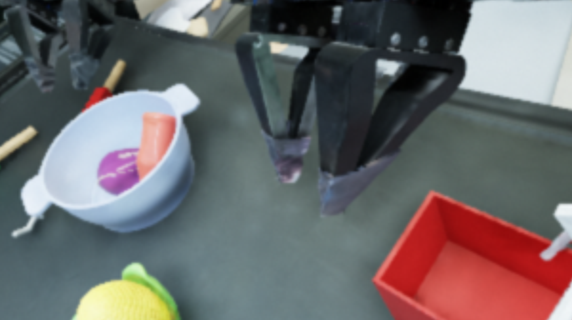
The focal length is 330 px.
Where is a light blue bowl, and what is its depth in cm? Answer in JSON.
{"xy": [77, 189], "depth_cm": 29.5}
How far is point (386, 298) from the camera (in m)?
0.17
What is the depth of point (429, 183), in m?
0.23
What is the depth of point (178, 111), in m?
0.26
